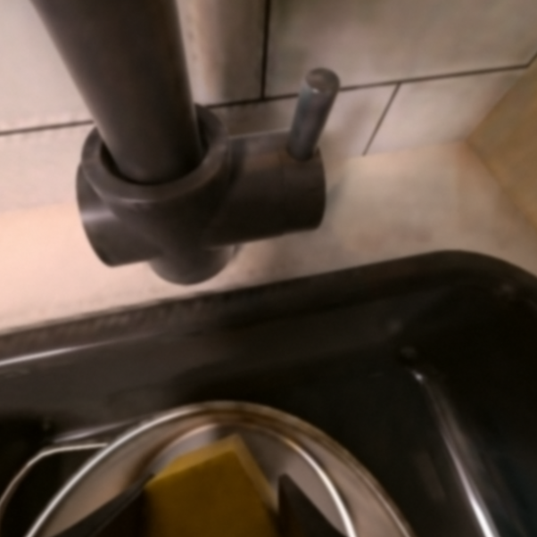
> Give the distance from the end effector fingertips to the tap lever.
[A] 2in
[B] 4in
B
